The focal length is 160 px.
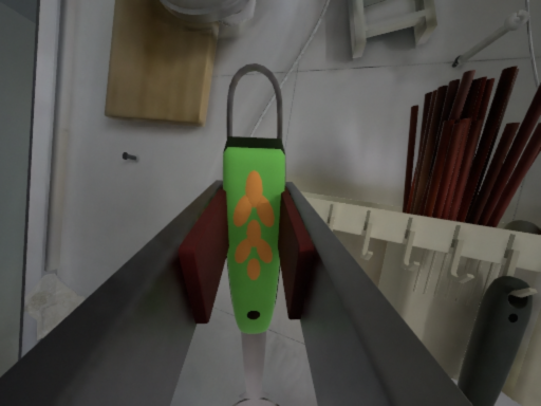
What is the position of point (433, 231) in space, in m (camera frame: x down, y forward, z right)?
(0.026, 0.150, 0.152)

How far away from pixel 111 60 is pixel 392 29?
518mm

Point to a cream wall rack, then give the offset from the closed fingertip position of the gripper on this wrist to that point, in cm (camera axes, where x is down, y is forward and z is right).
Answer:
[430,232], offset (2.5, 7.8, 15.7)

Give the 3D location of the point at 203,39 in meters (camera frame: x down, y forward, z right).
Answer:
(-0.290, 0.286, -0.119)

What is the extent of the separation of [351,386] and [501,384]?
253 millimetres

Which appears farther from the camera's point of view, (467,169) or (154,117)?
(154,117)

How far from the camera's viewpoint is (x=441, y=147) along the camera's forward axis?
0.138 metres

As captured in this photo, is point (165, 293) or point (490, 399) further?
point (490, 399)

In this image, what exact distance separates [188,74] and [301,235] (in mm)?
389

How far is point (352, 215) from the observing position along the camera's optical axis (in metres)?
0.169

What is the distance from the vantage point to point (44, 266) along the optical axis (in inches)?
17.55

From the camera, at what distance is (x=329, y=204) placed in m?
0.175

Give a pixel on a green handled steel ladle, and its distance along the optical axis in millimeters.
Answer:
[247, 260], 66 millimeters

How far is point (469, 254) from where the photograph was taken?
5.64 inches

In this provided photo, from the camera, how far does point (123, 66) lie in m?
0.333

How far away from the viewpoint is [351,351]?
19 mm

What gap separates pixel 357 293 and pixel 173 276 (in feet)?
0.097

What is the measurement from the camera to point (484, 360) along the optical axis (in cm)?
13.6

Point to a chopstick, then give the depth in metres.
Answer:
(499, 157), 0.130 metres

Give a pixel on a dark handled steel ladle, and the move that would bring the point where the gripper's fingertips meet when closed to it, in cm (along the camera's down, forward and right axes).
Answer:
(496, 320), offset (9.5, 6.0, 19.3)

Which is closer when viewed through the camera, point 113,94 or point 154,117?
point 154,117
